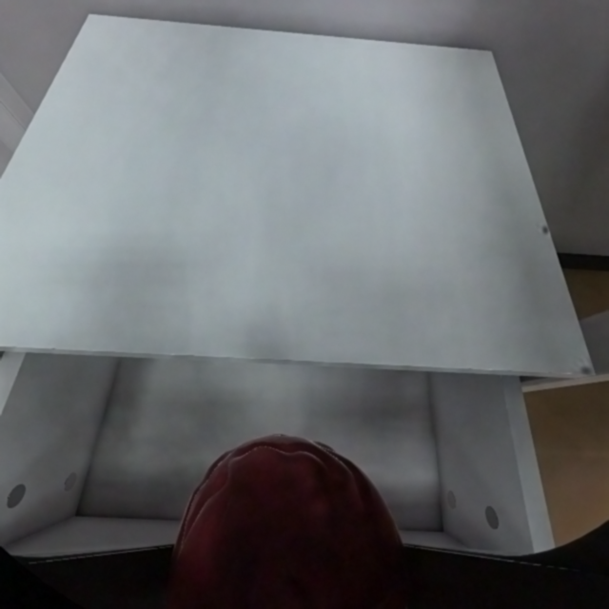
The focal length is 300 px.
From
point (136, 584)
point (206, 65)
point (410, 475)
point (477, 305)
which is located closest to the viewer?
point (136, 584)

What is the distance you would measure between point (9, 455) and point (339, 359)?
244mm

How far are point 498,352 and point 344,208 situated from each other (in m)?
0.147

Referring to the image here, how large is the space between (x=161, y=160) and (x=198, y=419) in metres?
0.255

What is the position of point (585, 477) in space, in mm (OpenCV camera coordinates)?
(554, 341, 596)

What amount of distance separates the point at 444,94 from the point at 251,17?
224 mm

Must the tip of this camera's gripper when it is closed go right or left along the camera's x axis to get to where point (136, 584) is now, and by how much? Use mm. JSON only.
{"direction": "left", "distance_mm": 35}

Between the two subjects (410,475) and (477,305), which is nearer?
(477,305)

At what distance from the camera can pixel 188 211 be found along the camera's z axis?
0.740 feet

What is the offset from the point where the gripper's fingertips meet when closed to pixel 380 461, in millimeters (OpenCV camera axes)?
(87, 86, 225)

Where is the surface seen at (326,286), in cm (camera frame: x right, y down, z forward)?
(1.5, -1.2, 20.9)

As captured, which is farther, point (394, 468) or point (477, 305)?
point (394, 468)

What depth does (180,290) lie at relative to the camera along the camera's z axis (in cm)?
20.1

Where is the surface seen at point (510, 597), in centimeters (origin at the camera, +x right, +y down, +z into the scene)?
(3.2, 4.6, 4.8)

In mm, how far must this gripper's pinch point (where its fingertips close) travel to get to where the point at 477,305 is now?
187

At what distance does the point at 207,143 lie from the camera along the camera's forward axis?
25.2 cm

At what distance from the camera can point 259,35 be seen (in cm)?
31.2

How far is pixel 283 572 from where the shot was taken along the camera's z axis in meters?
0.070

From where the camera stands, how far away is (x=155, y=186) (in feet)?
0.762

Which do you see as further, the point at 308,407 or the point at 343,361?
the point at 308,407

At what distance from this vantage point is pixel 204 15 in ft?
1.075

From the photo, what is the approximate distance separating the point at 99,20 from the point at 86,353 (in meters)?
0.346

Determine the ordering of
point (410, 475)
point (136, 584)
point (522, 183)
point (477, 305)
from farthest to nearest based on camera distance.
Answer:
point (410, 475) → point (522, 183) → point (477, 305) → point (136, 584)

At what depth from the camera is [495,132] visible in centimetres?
27.8

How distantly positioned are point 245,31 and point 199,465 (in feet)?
1.480

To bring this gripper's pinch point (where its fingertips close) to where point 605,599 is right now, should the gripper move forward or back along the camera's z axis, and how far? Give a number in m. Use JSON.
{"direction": "back", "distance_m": 0.065}

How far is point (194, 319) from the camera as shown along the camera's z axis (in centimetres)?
19.5
